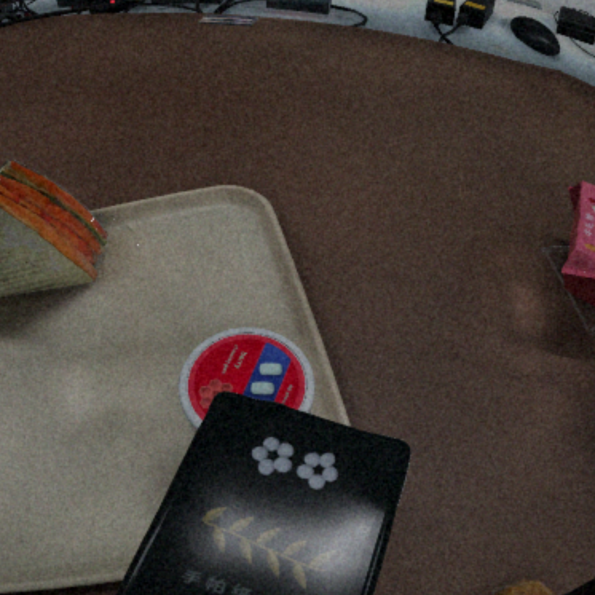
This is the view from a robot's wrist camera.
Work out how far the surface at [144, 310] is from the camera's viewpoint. 32.0 cm
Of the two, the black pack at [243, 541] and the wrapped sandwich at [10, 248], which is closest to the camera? the black pack
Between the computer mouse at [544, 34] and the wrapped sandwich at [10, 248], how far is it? 77.8 cm
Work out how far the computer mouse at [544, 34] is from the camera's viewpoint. 66.2 cm
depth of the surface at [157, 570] 10.0 cm
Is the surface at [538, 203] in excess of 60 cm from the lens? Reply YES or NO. NO
